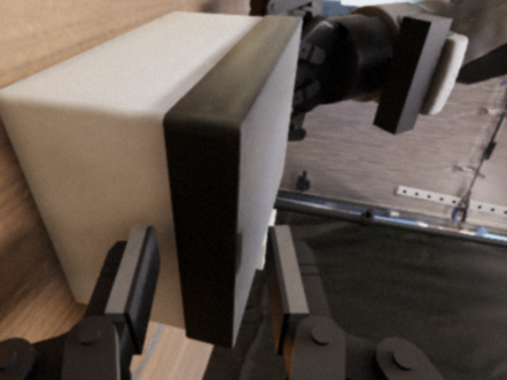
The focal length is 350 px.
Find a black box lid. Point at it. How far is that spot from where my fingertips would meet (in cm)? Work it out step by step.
Where the fingertips would meet: pixel (211, 255), depth ≈ 12.5 cm
Black box lid: pixel (231, 108), depth ≈ 10.4 cm
Forward = object depth − fingertip depth = 10.4 − 12.5 = -2.1 cm
Right of the fingertips ≈ 0.7 cm
Down from the fingertips ≈ -4.5 cm
Distance = √(forward² + right² + down²) = √((-2.1)² + 0.7² + (-4.5)²) = 5.0 cm
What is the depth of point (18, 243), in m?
0.138
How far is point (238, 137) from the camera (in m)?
0.097
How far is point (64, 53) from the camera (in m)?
0.144
